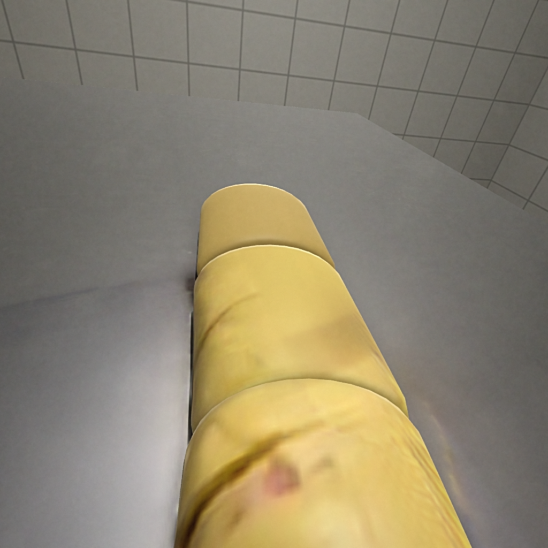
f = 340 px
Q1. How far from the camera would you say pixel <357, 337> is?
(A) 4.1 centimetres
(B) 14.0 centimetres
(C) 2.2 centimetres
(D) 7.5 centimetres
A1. B

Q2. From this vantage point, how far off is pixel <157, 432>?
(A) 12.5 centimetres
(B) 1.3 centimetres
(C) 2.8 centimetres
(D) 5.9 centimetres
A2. A

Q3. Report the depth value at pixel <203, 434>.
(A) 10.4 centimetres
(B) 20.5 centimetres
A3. A

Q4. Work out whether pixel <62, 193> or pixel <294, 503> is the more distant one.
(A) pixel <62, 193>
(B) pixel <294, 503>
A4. A

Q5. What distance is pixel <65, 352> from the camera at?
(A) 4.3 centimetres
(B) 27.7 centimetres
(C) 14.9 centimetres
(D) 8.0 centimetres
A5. C

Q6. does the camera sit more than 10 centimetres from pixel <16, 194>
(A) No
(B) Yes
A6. B

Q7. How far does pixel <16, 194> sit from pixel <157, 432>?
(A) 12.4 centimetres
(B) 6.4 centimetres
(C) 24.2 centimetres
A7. C

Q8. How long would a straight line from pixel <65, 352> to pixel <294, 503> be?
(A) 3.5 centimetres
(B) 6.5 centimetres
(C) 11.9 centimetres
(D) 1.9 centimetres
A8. C

